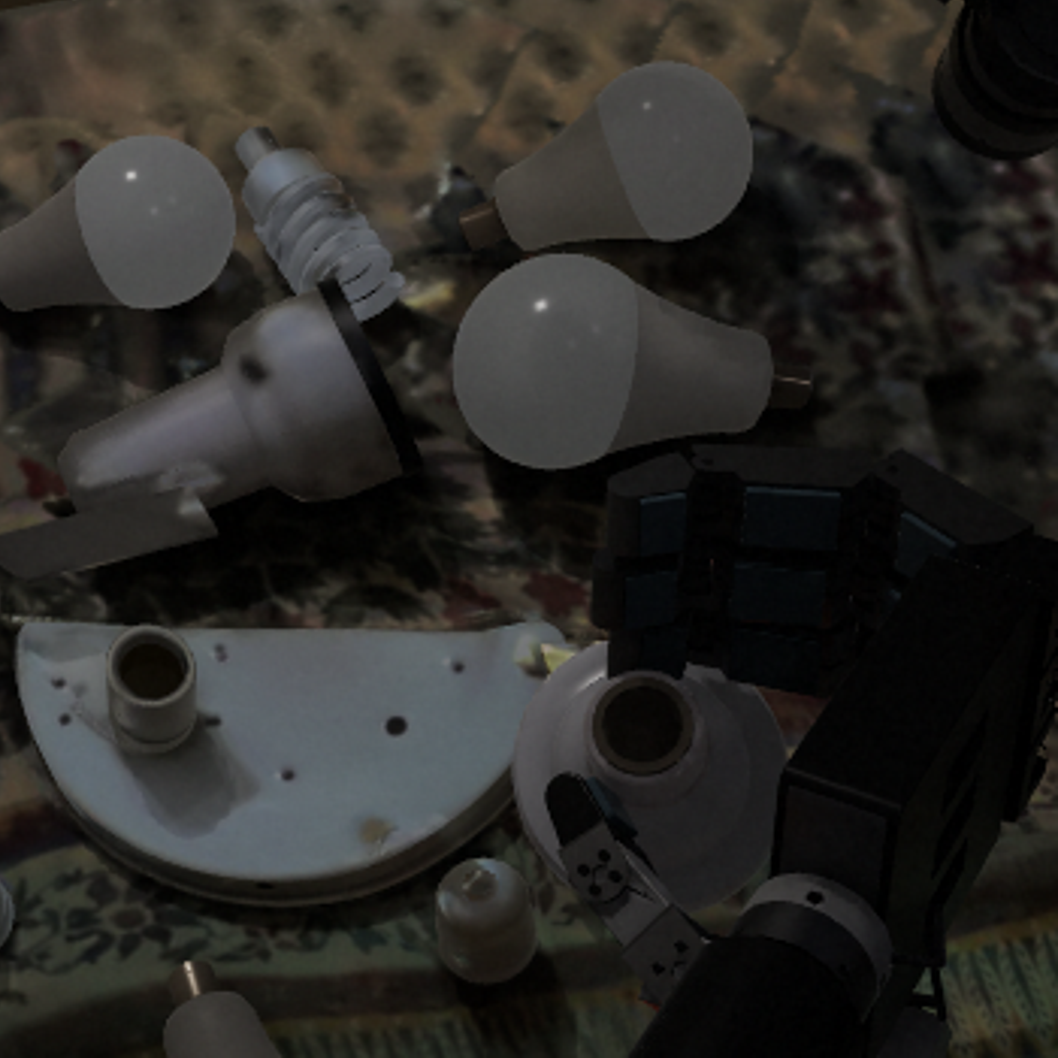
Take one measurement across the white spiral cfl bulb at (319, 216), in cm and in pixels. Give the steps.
Physical span ≈ 5.0 cm
Opposite edges: (269, 251), (351, 196)
Apparent span = √((351 − 269)² + (251 − 196)²) = 99 px
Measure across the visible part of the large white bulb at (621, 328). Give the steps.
Physical span ≈ 8.8 cm
Opposite edges: (607, 263), (646, 444)
Apparent span = √((646 − 607)² + (444 − 263)²) = 185 px
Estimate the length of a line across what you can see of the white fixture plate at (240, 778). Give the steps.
Physical span ≈ 13.1 cm
Opposite edges: (306, 629), (308, 909)
Apparent span = √((308 − 306)² + (909 − 629)²) = 280 px
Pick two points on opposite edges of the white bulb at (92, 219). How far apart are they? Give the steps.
Physical span ≈ 7.3 cm
Opposite edges: (91, 157), (94, 301)
Apparent span = √((94 − 91)² + (301 − 157)²) = 144 px
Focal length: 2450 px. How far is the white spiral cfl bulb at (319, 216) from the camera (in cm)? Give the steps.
Depth = focal length × physical span ÷ apparent span = 2450 × 5.0 ÷ 99 = 123.7 cm
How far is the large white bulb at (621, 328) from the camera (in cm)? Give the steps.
Depth = focal length × physical span ÷ apparent span = 2450 × 8.8 ÷ 185 = 116.5 cm
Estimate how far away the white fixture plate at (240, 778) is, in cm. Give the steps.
Depth = focal length × physical span ÷ apparent span = 2450 × 13.1 ÷ 280 = 114.6 cm
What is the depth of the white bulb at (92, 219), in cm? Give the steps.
Depth = focal length × physical span ÷ apparent span = 2450 × 7.3 ÷ 144 = 124.2 cm
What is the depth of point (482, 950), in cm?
103.7
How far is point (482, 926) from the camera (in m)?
1.023
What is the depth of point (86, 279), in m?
1.233
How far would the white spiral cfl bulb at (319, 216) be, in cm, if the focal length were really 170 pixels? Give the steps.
Depth = focal length × physical span ÷ apparent span = 170 × 5.0 ÷ 99 = 8.6 cm
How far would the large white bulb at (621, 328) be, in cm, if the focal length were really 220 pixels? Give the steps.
Depth = focal length × physical span ÷ apparent span = 220 × 8.8 ÷ 185 = 10.5 cm
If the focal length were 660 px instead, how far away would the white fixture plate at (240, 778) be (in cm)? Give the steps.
Depth = focal length × physical span ÷ apparent span = 660 × 13.1 ÷ 280 = 30.9 cm
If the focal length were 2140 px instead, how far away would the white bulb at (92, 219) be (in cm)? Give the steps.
Depth = focal length × physical span ÷ apparent span = 2140 × 7.3 ÷ 144 = 108.5 cm
